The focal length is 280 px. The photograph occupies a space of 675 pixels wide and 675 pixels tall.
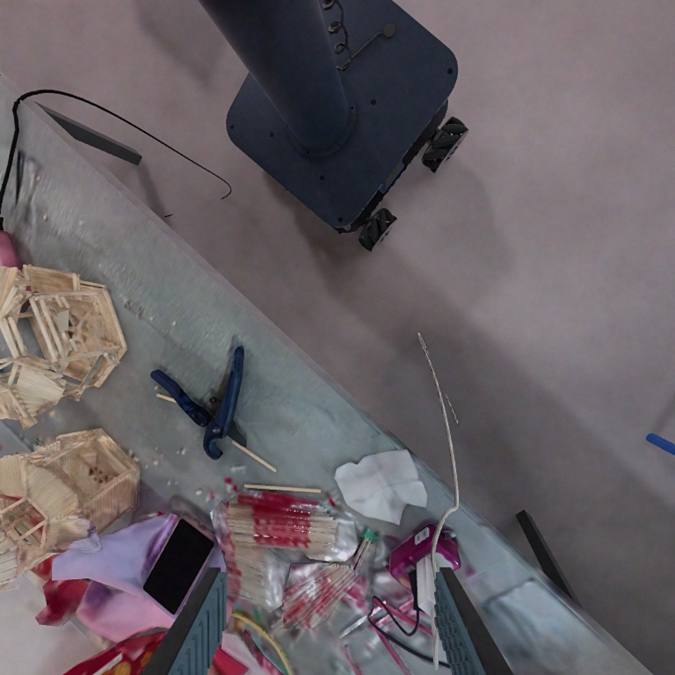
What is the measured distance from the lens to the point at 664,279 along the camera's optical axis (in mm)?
913

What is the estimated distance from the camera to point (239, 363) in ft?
1.357

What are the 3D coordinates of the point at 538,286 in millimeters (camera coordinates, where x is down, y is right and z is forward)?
(-180, 704, 987)

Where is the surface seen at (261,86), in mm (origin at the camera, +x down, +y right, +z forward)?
(-476, -144, 535)

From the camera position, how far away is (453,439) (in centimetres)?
116.5

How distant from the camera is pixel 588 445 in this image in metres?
1.067

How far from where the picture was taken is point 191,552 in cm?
51.0

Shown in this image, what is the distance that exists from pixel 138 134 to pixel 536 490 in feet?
7.149

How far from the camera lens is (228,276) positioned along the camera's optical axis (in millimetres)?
1209

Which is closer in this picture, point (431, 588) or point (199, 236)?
point (431, 588)

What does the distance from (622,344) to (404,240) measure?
83.3cm

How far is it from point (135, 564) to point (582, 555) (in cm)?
159.9

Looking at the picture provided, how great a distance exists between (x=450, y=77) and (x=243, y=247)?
33.84 inches

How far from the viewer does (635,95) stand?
0.832 metres

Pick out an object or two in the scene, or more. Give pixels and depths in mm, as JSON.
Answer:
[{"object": "wooden stick model", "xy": [89, 329], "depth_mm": 470}, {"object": "lavender paper sheet", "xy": [117, 555], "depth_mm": 486}, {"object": "white tissue", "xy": [378, 482], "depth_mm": 425}, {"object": "stick pavilion", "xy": [68, 471], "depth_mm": 556}, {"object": "smartphone", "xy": [166, 583], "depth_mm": 516}]

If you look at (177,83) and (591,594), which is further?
(591,594)

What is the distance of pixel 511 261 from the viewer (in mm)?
986

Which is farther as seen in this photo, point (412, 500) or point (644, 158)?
point (644, 158)
